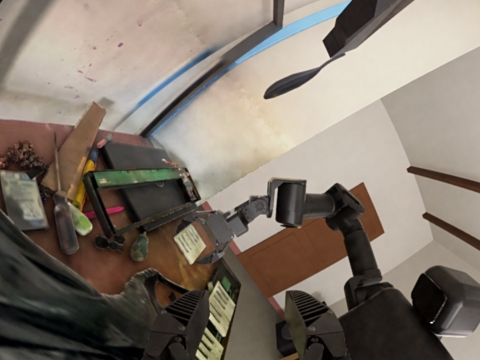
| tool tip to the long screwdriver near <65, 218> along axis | 109 millimetres |
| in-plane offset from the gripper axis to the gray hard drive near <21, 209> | left 310 millimetres, up 61 millimetres |
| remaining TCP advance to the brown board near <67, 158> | 197 millimetres |
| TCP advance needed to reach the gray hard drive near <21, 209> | 54 millimetres |
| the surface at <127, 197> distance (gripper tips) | 402 millimetres |
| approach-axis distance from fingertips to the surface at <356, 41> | 16 millimetres |
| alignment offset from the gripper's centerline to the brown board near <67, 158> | left 336 millimetres, up 132 millimetres |
